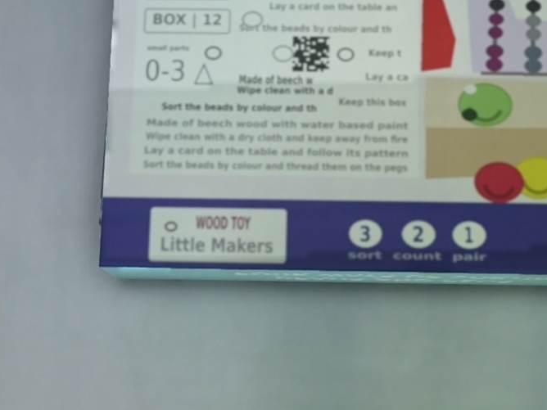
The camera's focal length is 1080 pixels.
Prompt: What's the range from the camera to the spot at (108, 23)?
Response: about 413 mm

Prompt: How far away does the spot at (203, 292) sit from the point where this was shot?
Response: about 393 mm

Prompt: Guess how far the spot at (308, 113) is from the lens.
Response: about 370 mm

Prompt: Let me check the distance from the spot at (108, 23) to the spot at (241, 65).
Response: about 69 mm

Prompt: Say the depth of the spot at (241, 65).
Response: about 374 mm

